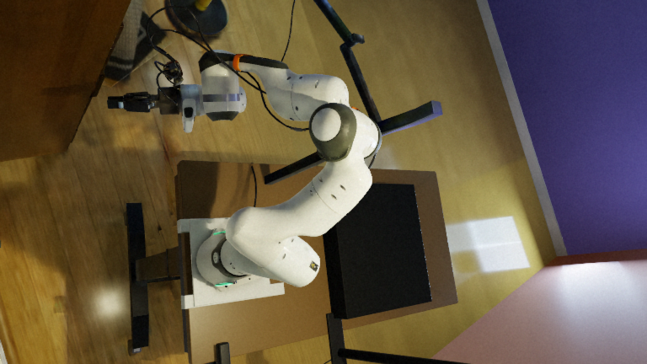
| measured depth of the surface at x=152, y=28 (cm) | 228 |
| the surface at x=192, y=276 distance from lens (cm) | 127 |
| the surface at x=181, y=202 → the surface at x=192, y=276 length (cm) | 23 |
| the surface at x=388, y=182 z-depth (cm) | 188 |
